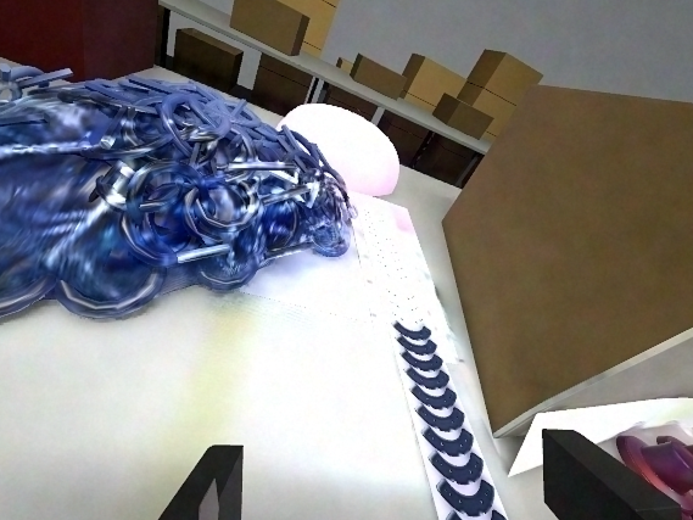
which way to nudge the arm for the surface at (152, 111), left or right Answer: left
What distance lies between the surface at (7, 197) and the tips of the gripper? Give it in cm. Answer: Looks like 32.5 centimeters.
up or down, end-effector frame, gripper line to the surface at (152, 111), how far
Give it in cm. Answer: Nudge it 18.3 centimeters up.
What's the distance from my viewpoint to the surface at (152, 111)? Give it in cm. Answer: That's 28.8 centimeters.
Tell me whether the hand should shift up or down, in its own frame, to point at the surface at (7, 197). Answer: You'd move up.
